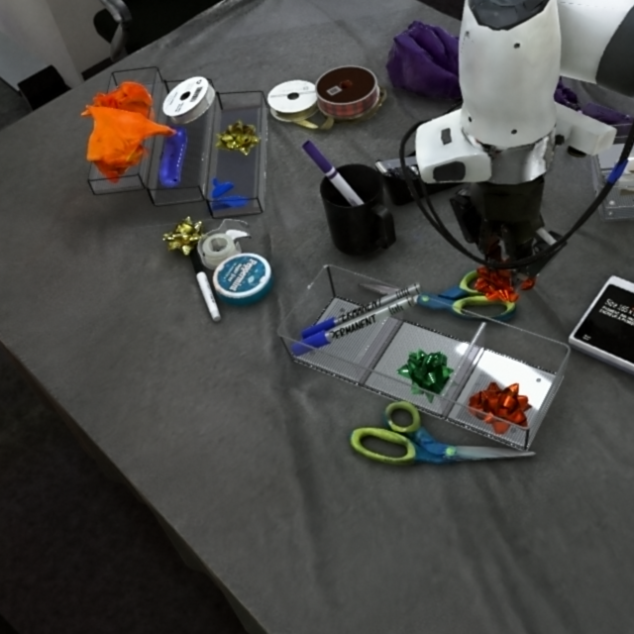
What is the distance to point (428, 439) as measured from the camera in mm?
1032

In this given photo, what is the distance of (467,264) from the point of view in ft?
3.95

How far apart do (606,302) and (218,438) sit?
19.79 inches

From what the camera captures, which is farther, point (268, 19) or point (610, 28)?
point (268, 19)

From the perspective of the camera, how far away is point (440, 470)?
101.8 cm

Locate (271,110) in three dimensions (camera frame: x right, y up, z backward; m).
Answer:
(-0.072, 0.334, -1.479)

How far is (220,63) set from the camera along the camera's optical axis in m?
1.59

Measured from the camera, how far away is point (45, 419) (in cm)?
207.0

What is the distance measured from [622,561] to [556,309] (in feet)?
1.10

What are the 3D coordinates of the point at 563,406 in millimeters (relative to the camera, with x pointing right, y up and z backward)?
(287, -105, -1045)

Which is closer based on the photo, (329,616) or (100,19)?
(329,616)

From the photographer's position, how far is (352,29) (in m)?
1.59

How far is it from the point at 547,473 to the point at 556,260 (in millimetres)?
321

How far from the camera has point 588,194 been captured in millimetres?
1254

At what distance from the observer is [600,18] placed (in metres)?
0.76

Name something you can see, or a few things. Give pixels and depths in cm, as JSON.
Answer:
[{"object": "white ribbon spool", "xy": [300, 105], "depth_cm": 144.5}, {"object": "small tape roll", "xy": [218, 240], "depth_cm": 128.4}, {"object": "purple umbrella", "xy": [418, 49], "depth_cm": 138.3}]

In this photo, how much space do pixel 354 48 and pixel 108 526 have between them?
1.05 metres

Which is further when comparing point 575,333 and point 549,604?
point 575,333
